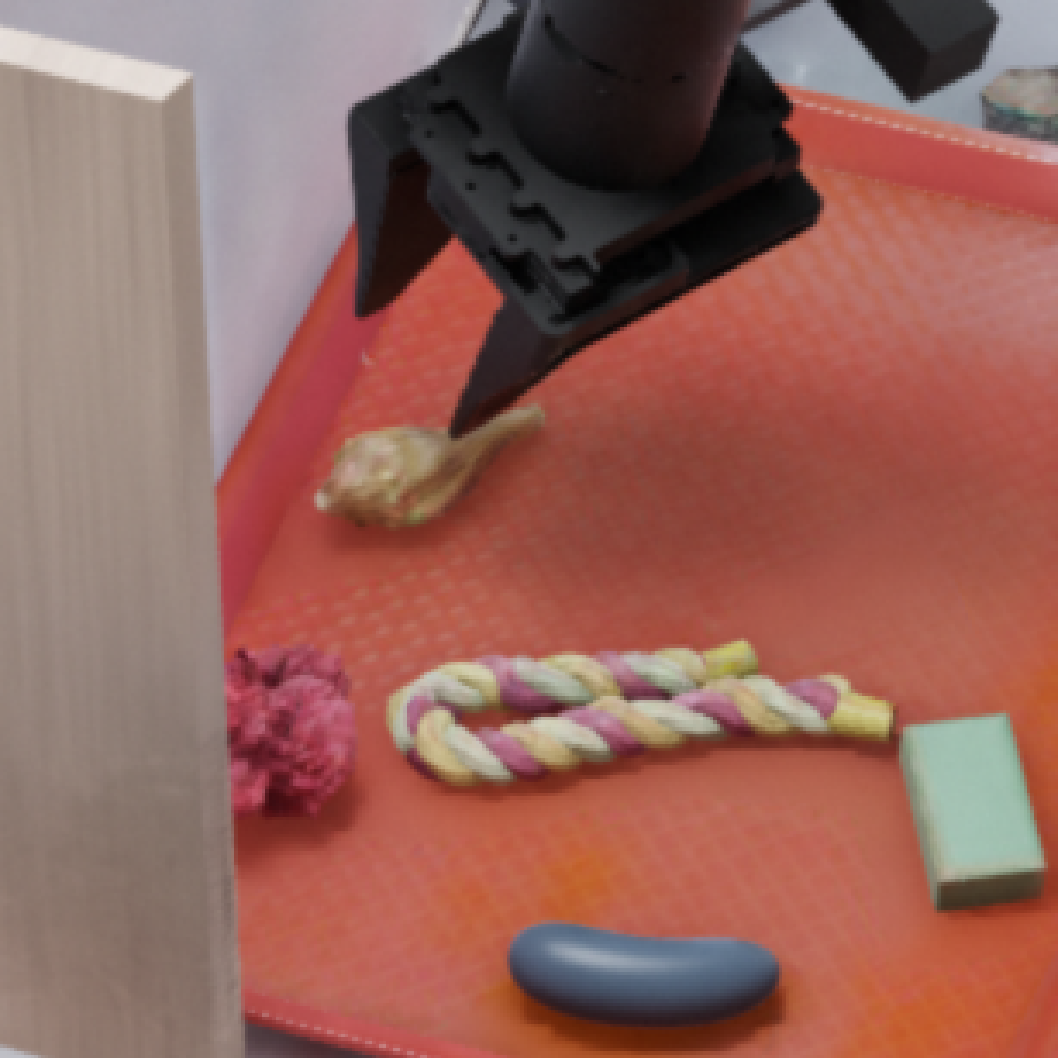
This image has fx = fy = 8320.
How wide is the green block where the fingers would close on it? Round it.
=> about 3 centimetres
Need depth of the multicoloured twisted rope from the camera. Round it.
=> about 236 centimetres
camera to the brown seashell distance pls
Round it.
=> about 241 centimetres
